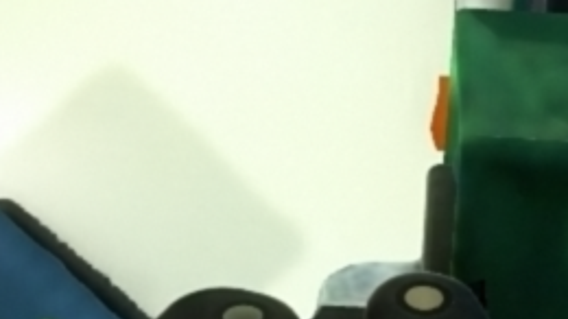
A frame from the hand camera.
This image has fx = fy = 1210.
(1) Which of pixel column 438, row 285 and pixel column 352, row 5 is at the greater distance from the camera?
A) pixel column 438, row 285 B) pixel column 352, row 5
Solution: B) pixel column 352, row 5
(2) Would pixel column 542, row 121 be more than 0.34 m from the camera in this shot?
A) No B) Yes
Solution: A) No
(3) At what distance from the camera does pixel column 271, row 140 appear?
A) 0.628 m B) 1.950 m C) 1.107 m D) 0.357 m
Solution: D) 0.357 m
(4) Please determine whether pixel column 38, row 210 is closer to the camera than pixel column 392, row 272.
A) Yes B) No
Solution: B) No
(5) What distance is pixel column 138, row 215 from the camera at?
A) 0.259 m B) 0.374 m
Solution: B) 0.374 m
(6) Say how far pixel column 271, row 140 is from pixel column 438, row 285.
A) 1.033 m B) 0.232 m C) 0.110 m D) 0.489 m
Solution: B) 0.232 m
